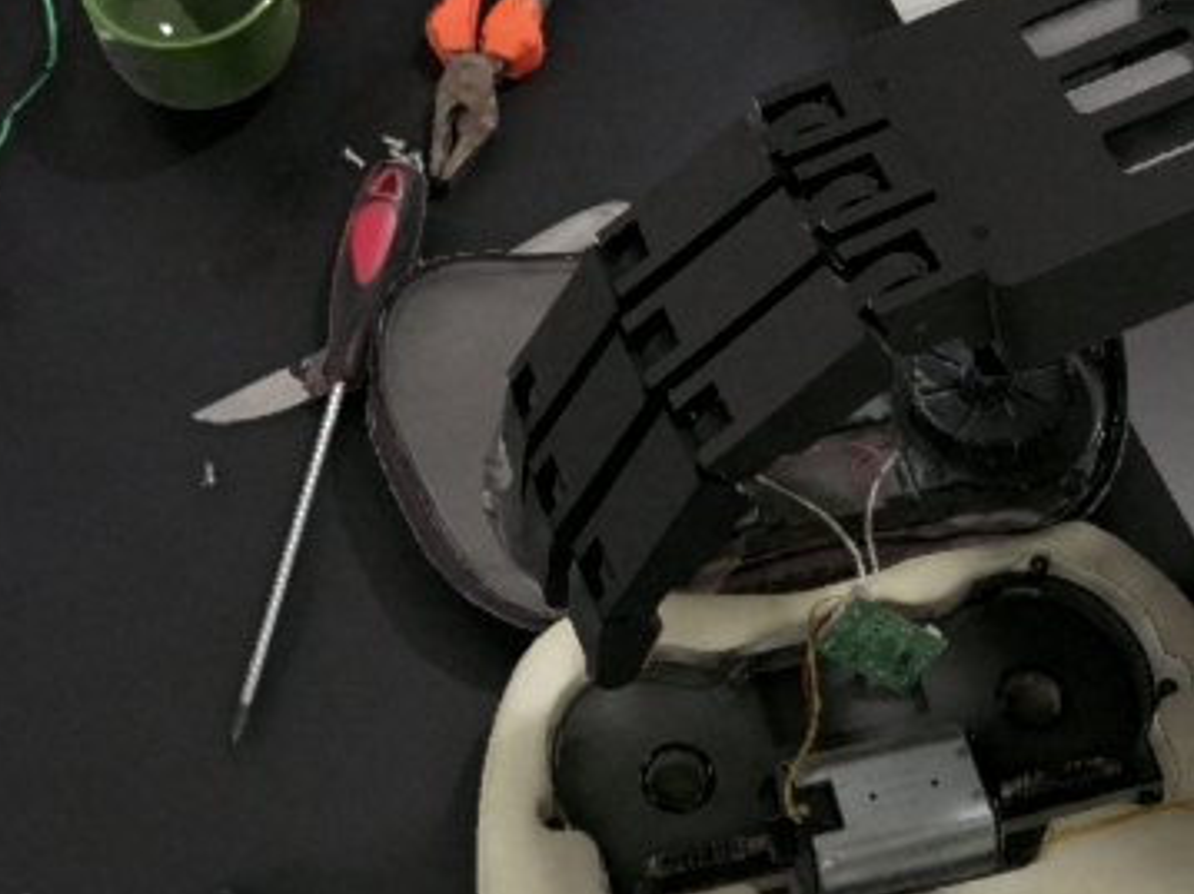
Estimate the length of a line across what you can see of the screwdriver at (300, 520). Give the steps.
True span ≈ 25.9 cm
Endpoints: (239, 737), (404, 159)
Apparent span = √((404 - 239)² + (737 - 159)²) = 601 px
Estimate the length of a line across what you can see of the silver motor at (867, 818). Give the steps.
True span ≈ 17.5 cm
Endpoints: (645, 868), (1116, 764)
Apparent span = √((1116 - 645)² + (868 - 764)²) = 482 px
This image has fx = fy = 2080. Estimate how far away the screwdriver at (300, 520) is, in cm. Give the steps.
Distance = focal length · true span / apparent span = 2080 · 25.9 / 601 = 89.6 cm
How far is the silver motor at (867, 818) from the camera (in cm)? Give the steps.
Distance = focal length · true span / apparent span = 2080 · 17.5 / 482 = 75.5 cm
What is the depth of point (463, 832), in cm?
78.9
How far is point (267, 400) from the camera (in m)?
0.886
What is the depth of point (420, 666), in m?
0.825
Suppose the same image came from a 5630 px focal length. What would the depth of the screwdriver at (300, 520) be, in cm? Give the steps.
Distance = focal length · true span / apparent span = 5630 · 25.9 / 601 = 242.6 cm
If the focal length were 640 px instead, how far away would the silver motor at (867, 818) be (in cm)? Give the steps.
Distance = focal length · true span / apparent span = 640 · 17.5 / 482 = 23.2 cm
